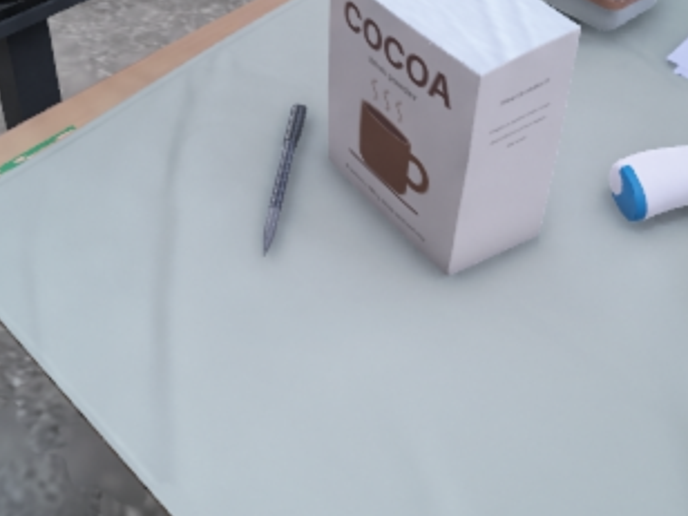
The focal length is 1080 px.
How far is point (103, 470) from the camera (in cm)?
115.8
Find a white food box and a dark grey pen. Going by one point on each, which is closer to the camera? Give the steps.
White food box: pixel (405, 135), depth ≈ 64.5 cm
Dark grey pen: pixel (284, 166), depth ≈ 74.3 cm
Depths: 64.5 < 74.3
Closer: white food box
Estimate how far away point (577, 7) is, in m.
0.856
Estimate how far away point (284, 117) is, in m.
0.796
